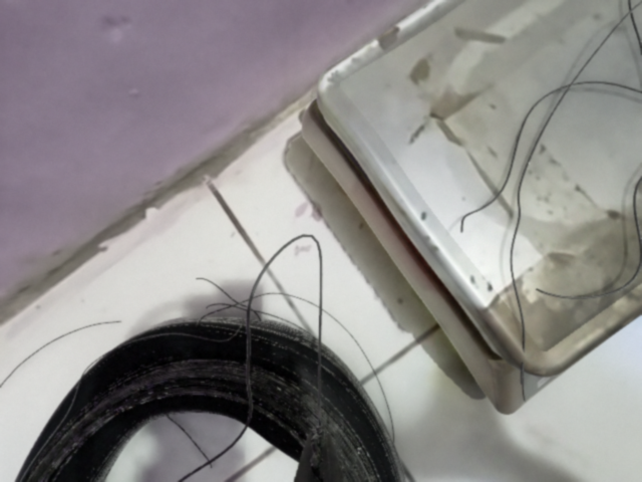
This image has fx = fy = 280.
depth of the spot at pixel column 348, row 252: 297 millimeters
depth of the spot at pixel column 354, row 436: 227 millimeters
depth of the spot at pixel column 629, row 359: 284 millimeters
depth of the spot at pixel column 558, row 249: 164 millimeters
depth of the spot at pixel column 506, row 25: 182 millimeters
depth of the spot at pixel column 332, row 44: 261 millimeters
